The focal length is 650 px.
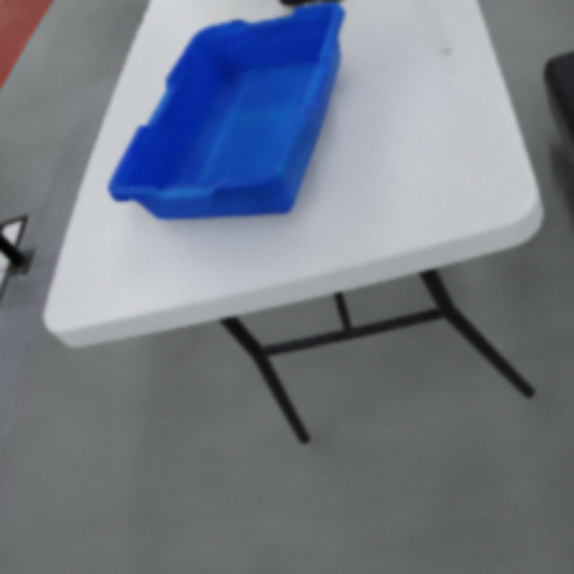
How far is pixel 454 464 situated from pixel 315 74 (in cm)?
84.4

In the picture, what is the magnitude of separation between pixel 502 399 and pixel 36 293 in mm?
1517

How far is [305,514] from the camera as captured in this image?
1.307m

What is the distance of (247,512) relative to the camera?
1.363 m

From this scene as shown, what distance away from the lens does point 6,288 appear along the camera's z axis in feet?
7.122

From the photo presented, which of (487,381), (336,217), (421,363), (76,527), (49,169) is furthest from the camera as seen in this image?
(49,169)

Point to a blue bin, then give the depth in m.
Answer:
[245, 147], 0.799 m

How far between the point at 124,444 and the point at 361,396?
623mm

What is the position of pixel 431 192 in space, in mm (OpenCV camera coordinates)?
(146, -94, 638)

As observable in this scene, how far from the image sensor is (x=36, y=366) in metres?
1.885

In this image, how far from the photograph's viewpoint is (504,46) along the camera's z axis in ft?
6.032

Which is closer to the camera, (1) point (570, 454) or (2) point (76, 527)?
(1) point (570, 454)

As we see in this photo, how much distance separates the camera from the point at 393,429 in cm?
133.1

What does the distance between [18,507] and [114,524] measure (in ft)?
1.117

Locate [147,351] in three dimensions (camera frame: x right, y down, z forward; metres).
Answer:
(-0.378, 0.181, 1.739)

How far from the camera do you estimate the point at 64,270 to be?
2.671 feet

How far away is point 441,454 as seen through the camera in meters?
1.256
